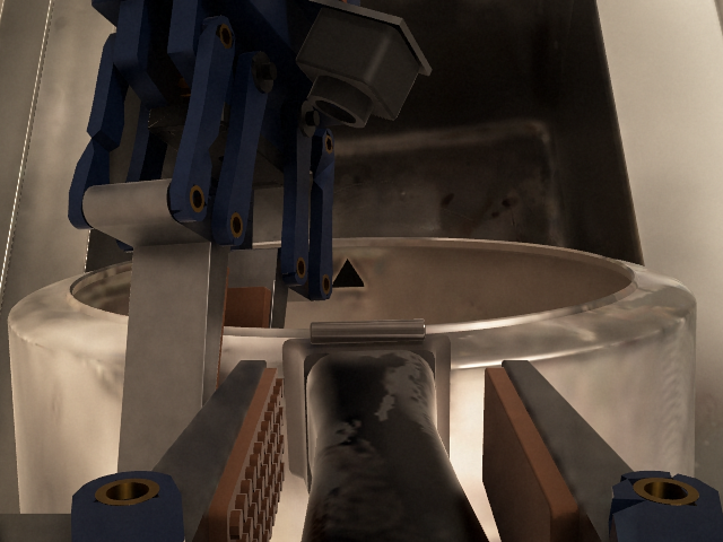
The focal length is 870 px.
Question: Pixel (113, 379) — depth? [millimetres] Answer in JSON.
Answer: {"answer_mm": 223}

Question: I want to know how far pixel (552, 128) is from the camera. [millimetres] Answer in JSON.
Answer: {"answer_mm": 964}

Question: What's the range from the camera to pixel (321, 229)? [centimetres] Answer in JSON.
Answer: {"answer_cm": 25.9}

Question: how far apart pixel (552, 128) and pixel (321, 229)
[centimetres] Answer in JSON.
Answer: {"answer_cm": 75.5}

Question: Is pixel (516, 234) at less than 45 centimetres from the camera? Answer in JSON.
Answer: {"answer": false}

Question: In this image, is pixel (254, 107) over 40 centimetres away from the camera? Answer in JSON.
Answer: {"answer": false}

